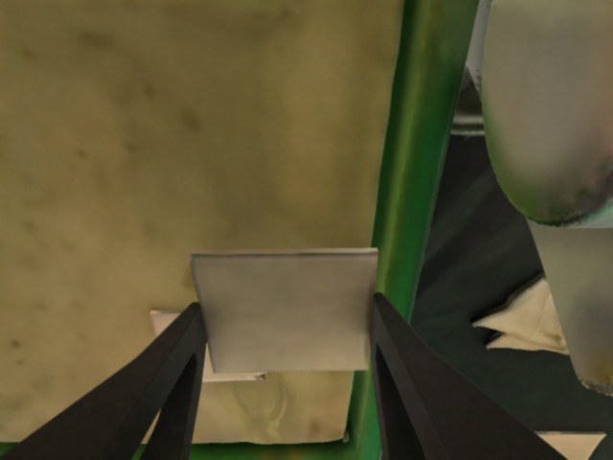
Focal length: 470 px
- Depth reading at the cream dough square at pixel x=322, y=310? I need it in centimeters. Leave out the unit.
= 13.9
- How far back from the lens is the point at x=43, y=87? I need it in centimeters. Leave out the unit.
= 14.8
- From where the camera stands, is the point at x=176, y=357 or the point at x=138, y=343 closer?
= point at x=176, y=357
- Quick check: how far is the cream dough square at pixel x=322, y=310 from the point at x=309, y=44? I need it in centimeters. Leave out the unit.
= 7.8
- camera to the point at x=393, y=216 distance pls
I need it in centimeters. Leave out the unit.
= 15.2
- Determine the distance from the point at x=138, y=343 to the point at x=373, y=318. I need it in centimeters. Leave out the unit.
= 13.2
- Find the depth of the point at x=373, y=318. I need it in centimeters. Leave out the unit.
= 13.6
